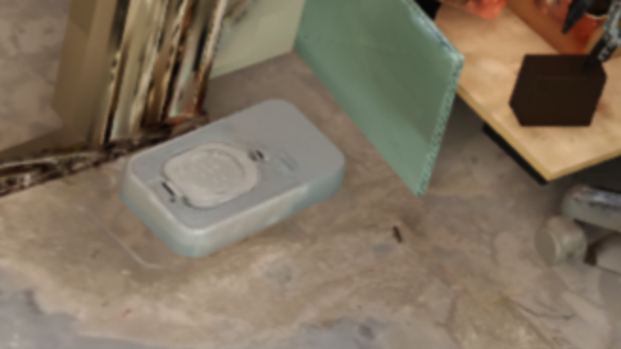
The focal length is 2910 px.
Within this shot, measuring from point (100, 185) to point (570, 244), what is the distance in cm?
58.3

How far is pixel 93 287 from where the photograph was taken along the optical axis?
3.438 m

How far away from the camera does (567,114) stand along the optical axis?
3591 millimetres

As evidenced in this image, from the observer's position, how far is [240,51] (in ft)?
12.371

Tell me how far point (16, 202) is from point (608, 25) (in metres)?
0.744

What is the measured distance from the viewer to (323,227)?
3.599 meters

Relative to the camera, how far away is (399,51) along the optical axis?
11.933 feet

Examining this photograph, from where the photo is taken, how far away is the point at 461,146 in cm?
374.2

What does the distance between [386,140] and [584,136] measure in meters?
0.265

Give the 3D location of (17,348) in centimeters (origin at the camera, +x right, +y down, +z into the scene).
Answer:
(-33.5, 19.9, 334.4)

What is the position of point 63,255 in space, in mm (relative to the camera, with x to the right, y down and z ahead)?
(-294, 96, 3467)

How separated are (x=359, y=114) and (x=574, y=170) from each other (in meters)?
0.326

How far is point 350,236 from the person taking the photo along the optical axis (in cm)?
359.7

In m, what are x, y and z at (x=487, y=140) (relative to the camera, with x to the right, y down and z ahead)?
(0.229, -0.044, 3.749)

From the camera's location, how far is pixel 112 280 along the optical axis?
11.328 ft

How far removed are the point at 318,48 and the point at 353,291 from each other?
41.2cm

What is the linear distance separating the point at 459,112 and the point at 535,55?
23.7cm

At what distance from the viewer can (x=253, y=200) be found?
354.6cm
